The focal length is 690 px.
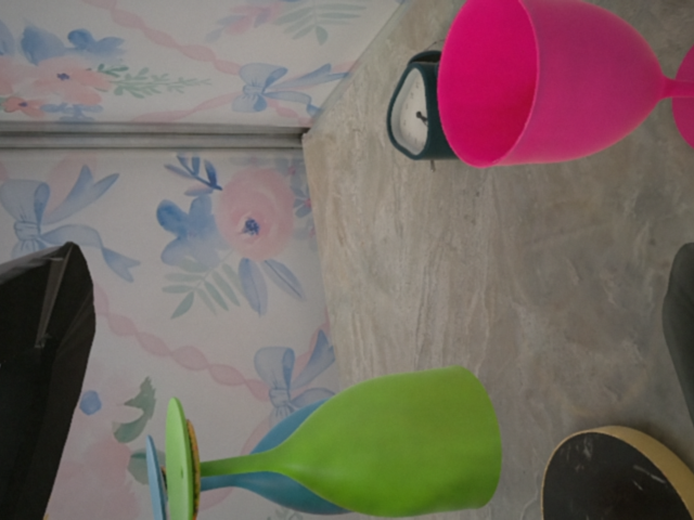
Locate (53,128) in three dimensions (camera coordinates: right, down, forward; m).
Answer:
(-0.395, -0.177, 0.935)

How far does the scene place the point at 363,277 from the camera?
34.29 inches

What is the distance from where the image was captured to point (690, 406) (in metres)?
0.10

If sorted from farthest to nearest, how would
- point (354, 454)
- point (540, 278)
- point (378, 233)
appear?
point (378, 233) > point (540, 278) > point (354, 454)

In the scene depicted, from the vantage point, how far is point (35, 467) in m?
0.09

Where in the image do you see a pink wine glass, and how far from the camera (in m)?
[524, 60], 0.375 m

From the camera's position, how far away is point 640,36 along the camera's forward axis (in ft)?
1.08

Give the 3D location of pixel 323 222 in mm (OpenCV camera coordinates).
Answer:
(-33, -53, 983)

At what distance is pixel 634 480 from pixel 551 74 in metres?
0.29

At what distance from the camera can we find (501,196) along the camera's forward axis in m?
0.60

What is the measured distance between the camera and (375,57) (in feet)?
2.63

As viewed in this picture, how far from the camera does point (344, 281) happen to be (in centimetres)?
92.9

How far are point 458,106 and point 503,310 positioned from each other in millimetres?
280

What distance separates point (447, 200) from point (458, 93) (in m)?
0.32

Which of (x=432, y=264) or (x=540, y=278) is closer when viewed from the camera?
(x=540, y=278)

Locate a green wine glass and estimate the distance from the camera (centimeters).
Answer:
(380,437), 35.6 centimeters

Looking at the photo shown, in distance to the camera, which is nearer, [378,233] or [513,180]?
[513,180]

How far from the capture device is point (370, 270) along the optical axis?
33.54 inches

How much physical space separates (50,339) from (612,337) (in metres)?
0.46
